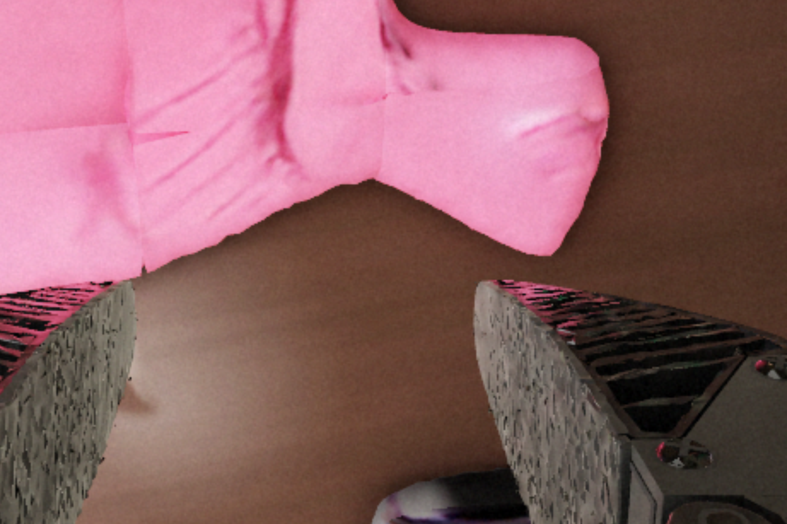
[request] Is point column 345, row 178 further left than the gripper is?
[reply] Nope
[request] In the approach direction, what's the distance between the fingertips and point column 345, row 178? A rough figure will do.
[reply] 0.26 meters
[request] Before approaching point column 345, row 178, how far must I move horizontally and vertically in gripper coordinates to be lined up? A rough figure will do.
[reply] Right: 0.01 meters; down: 0.04 meters
